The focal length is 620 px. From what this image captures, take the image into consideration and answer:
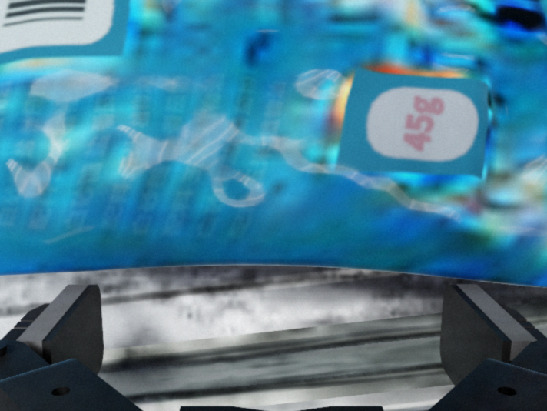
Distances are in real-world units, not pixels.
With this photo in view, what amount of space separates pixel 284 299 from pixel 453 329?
51 millimetres

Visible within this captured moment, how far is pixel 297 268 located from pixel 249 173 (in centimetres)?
4.7

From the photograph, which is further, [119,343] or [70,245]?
[119,343]

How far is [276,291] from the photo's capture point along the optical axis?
179 mm

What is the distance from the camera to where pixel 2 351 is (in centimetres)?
10.6

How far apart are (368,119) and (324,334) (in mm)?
66

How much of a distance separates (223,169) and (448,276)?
2.35 inches

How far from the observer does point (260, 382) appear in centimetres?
15.8

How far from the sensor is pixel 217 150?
13.9 cm

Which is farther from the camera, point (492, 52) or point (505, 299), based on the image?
point (505, 299)

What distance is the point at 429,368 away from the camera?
0.521 feet

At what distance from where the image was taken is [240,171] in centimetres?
14.1

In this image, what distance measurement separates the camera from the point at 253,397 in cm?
15.6

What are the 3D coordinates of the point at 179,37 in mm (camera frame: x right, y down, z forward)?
(-22, -39, 144)

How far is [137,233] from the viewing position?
0.141 meters

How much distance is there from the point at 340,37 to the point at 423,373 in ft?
0.282

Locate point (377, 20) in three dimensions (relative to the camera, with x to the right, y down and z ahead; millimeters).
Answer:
(24, -43, 145)

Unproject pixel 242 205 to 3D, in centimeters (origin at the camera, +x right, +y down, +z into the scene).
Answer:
(-0.7, 0.0, 14.1)

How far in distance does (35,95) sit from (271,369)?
9.1 cm

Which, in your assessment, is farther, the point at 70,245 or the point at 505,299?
the point at 505,299

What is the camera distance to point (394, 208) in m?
0.141
